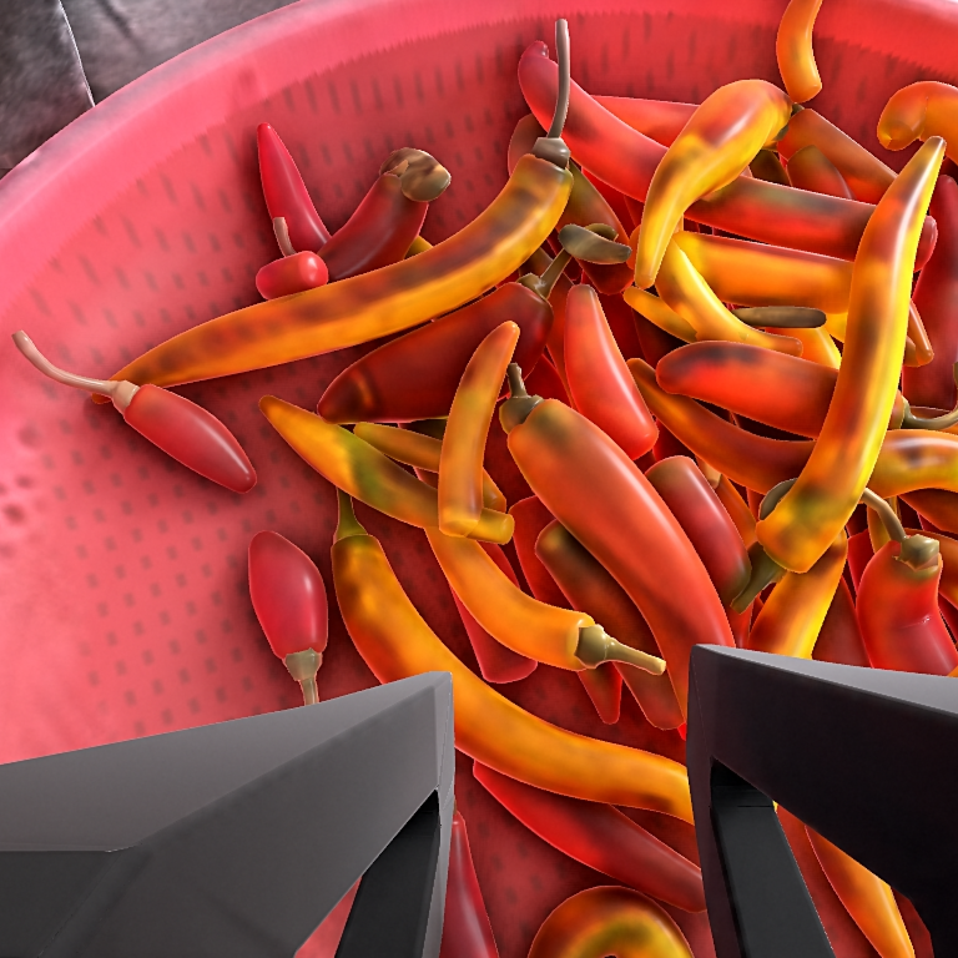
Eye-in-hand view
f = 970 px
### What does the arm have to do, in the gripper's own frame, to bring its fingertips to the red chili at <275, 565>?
In the end effector's own frame, reaching the red chili at <275, 565> takes a move of 59 mm to the left, 16 mm down and 94 mm forward.

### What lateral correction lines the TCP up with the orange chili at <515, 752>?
For the orange chili at <515, 752>: 8 mm to the left.

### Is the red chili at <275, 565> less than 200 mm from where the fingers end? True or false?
true

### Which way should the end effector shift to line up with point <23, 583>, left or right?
Left, judging by the image.

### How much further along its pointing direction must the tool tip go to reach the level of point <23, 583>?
Roughly 95 mm.

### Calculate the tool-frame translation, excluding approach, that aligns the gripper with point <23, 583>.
The in-plane displacement from the gripper axis to point <23, 583> amounts to 112 mm to the left and 20 mm down.

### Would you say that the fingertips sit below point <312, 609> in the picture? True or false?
True.

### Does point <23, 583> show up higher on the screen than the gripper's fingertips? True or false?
True.

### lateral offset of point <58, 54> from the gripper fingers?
Approximately 119 mm to the left.

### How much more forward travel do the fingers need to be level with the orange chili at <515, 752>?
Looks like 69 mm.

